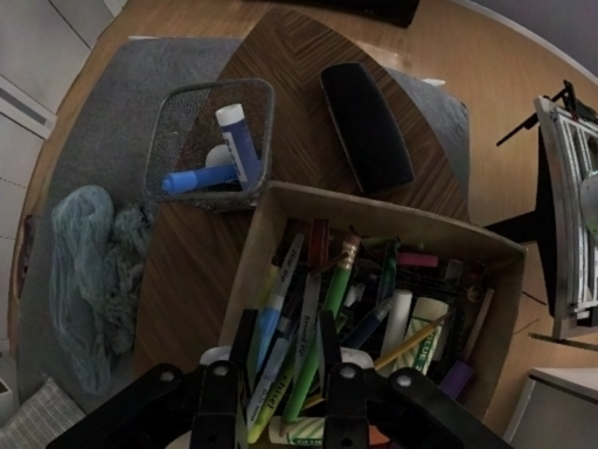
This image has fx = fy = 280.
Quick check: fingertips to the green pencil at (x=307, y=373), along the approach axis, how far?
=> 3.8 cm
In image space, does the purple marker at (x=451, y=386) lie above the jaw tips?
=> no
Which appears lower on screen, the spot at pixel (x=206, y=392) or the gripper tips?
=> the spot at pixel (x=206, y=392)
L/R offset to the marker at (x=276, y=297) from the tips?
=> left: 1.3 cm
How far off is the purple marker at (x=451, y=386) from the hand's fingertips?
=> 15.2 cm
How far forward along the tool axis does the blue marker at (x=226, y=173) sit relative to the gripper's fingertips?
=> 13.3 cm
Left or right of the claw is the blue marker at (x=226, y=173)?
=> left
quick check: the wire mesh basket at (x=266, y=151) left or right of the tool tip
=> left
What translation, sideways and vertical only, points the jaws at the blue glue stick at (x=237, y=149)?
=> left: 4.6 cm, up: 8.0 cm
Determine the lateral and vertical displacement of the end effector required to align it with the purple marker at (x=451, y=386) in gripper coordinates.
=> right: 12.4 cm, down: 8.6 cm
